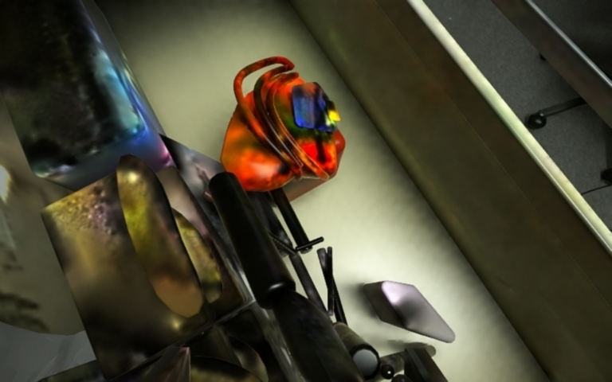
To line the gripper up with the surface at (218, 381) in its own frame, it must move 4.7 cm down.
The camera depth at the surface at (300, 177) is 24.6 cm.
Distance from the fingertips to the surface at (531, 6): 17.3 cm.
The side offset from the fingertips to the surface at (218, 381) works out to 4.7 cm left.
In this camera frame, the fingers aim at the surface at (300, 177) once they move up.
